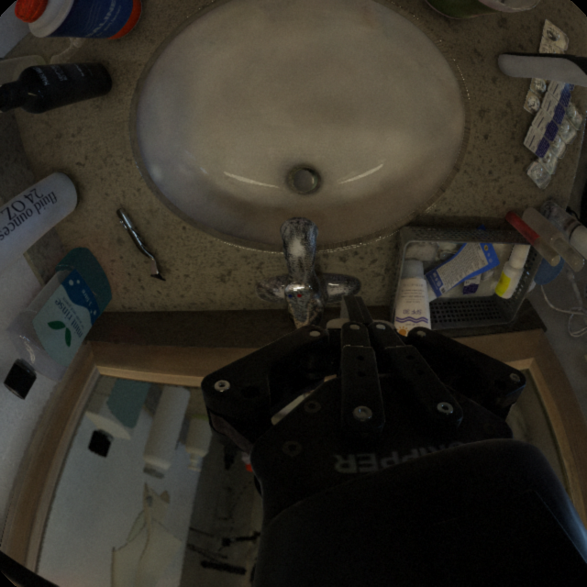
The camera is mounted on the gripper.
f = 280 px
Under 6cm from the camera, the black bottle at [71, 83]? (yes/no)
no
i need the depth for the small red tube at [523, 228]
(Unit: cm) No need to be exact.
27cm
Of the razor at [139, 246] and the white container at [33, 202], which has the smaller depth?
the white container
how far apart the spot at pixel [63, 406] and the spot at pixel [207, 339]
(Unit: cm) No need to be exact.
29cm
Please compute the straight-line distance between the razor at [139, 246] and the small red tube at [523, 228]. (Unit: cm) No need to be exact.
54cm
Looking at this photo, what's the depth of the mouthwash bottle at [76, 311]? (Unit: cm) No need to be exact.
35cm
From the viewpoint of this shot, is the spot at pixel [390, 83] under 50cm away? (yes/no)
yes
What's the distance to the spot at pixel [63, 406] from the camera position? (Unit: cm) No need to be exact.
32cm
